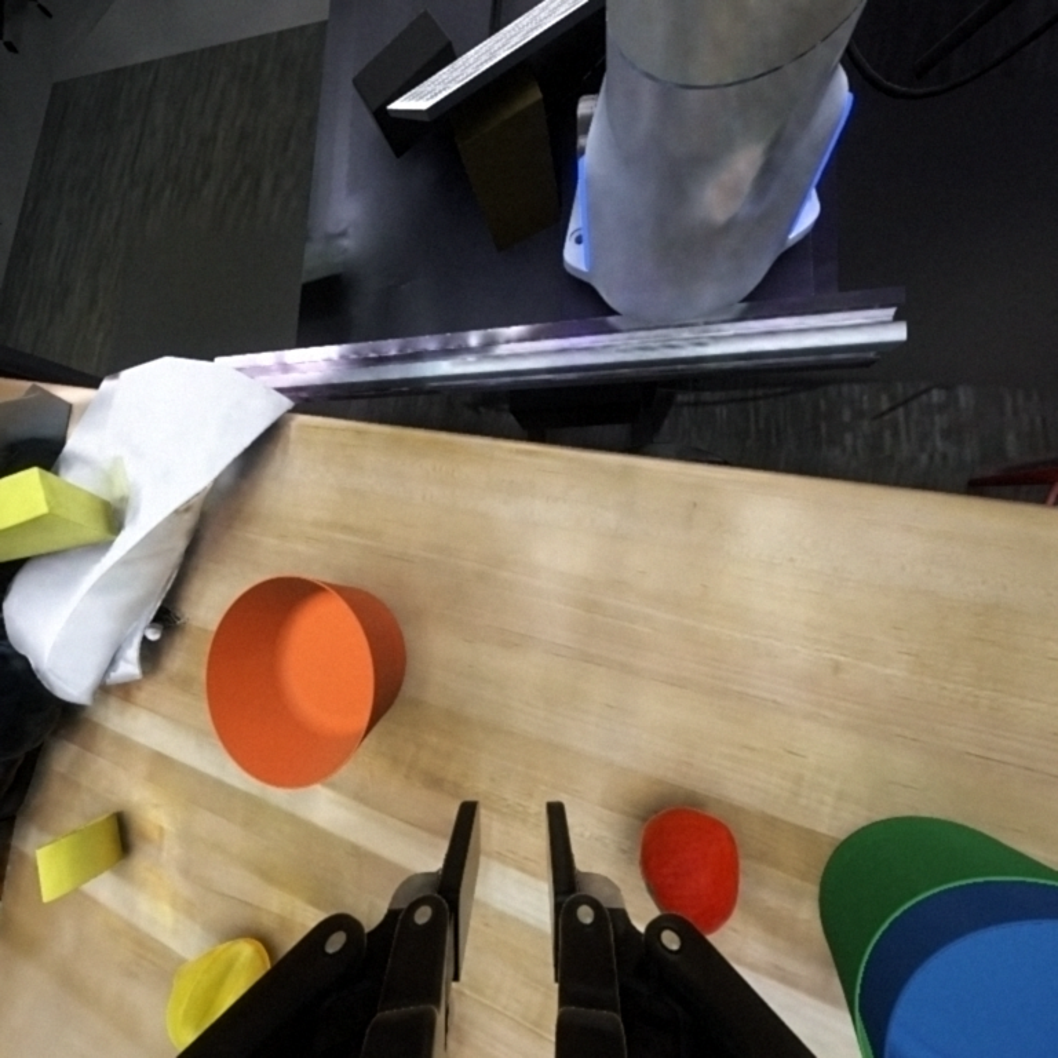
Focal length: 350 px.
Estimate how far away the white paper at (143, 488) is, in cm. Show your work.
Actual size: about 28.2 cm
Opposite edges: (38, 677), (214, 362)
Size in pixels = sqrt((214 - 38)^2 + (677 - 362)^2) = 361 px
Distance from the camera = focal length * actual size / size in pixels = 350 * 28.2 / 361 = 27.3 cm
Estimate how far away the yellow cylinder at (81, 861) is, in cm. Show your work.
Actual size: about 3.8 cm
Opposite edges: (67, 833), (90, 879)
Size in pixels = sqrt((90 - 67)^2 + (879 - 833)^2) = 51 px
Distance from the camera = focal length * actual size / size in pixels = 350 * 3.8 / 51 = 26.1 cm
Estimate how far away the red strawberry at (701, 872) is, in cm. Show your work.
Actual size: about 4.3 cm
Opposite edges: (640, 872), (739, 872)
Size in pixels = 739 - 640 = 99 px
Distance from the camera = focal length * actual size / size in pixels = 350 * 4.3 / 99 = 15.2 cm
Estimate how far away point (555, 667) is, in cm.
21.8
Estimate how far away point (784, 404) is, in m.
1.086
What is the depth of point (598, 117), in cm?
21.3
